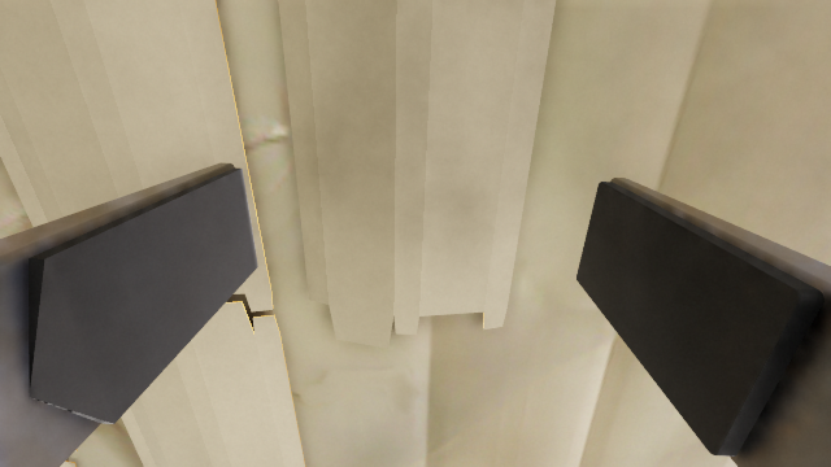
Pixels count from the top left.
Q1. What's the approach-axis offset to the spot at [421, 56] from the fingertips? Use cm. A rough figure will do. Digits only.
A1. 3

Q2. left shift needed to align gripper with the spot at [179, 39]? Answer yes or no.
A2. Yes.

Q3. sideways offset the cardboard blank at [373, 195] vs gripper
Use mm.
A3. 16 left

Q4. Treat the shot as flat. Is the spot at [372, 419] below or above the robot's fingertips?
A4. Below.

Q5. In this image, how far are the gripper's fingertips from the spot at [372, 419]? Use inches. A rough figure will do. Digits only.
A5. 5

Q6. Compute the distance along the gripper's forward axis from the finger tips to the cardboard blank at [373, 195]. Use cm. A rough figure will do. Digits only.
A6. 3

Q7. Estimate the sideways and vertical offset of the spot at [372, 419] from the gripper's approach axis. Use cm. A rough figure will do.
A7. 2 left / 12 down

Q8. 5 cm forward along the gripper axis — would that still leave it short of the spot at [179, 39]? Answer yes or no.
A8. No.

